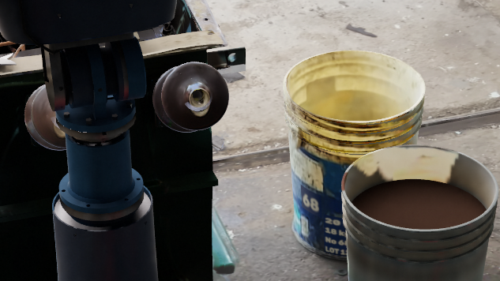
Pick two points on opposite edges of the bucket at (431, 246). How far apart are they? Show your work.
Real size ≈ 27.0 cm
Opposite edges: (347, 257), (485, 257)
Size in pixels = 485 − 347 = 138 px
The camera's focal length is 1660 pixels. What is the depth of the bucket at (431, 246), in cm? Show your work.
Distance from the camera = focal length × real size ÷ size in pixels = 1660 × 27.0 ÷ 138 = 324.8 cm
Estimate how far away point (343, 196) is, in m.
3.24
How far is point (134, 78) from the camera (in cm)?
252.5
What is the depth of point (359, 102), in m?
3.73
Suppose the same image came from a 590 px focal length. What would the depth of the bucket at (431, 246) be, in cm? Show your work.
Distance from the camera = focal length × real size ÷ size in pixels = 590 × 27.0 ÷ 138 = 115.4 cm
